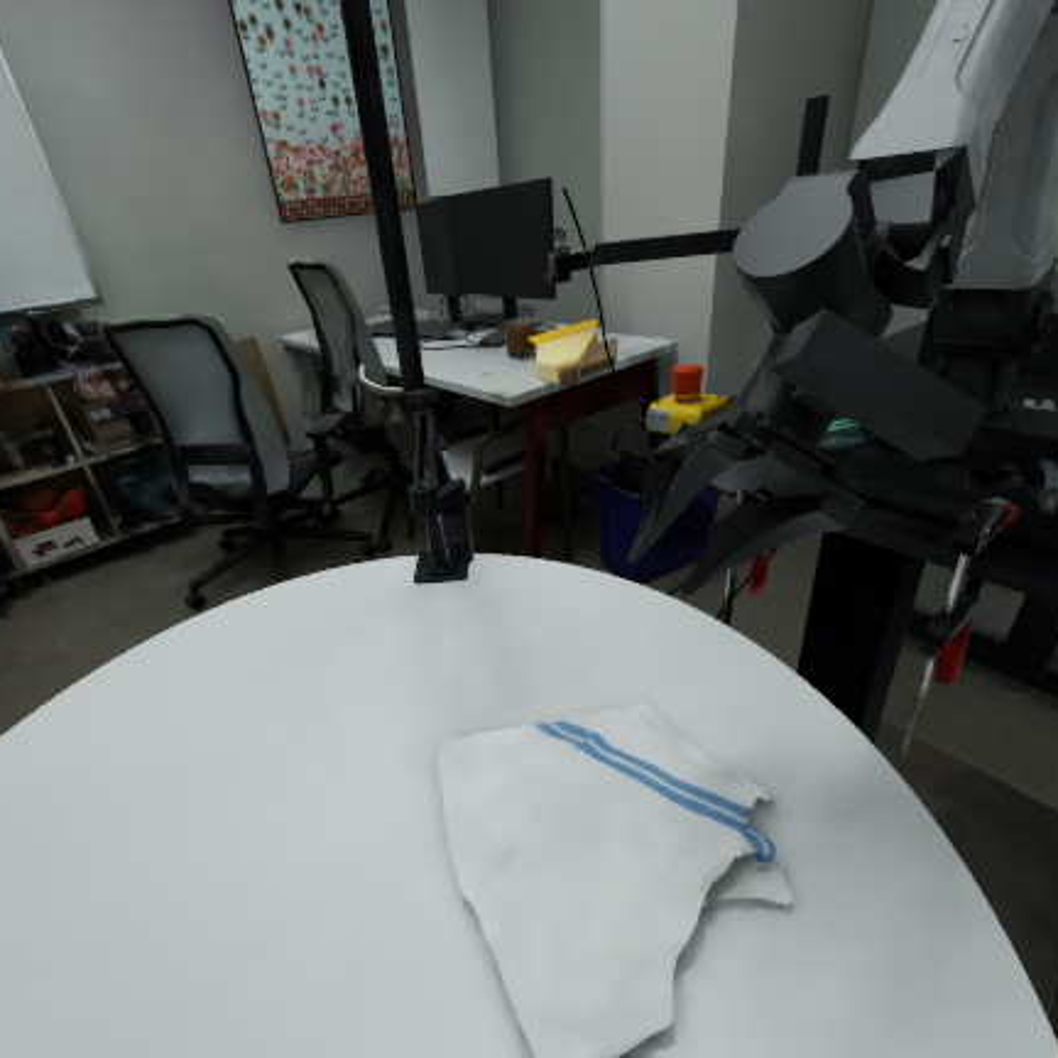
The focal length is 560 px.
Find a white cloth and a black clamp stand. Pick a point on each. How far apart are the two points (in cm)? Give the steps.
White cloth: at (620, 870), depth: about 40.7 cm
Black clamp stand: at (407, 331), depth: about 64.6 cm
Difference in the image plane: about 50.7 cm
Depth difference = 64.6 - 40.7 = 23.9 cm
Total distance = sqrt(difference in the image plane^2 + depth difference^2) = sqrt(50.7^2 + 23.9^2) = 56.1 cm
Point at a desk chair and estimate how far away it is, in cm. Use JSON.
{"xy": [344, 361], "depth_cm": 209.0}
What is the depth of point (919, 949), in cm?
36.3
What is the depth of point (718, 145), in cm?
153.4
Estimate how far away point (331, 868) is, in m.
0.447
